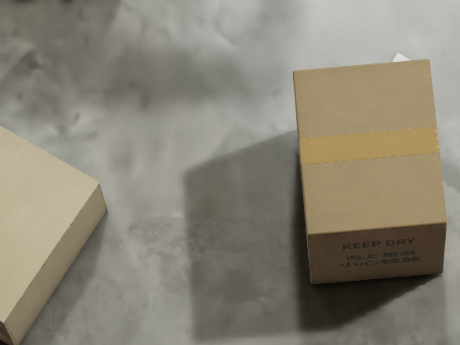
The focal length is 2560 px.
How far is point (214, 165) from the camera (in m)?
4.590
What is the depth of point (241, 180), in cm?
458.0
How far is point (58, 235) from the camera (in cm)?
438.8
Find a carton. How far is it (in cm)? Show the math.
Location: (384, 112)
Endpoints: (362, 64), (381, 278)
Apparent span = √((381 - 362)² + (278 - 64)²) = 215 px
Actual span ≈ 38.7 cm
Distance from the camera = focal length × actual span / apparent span = 2560 × 38.7 / 215 = 460.8 cm
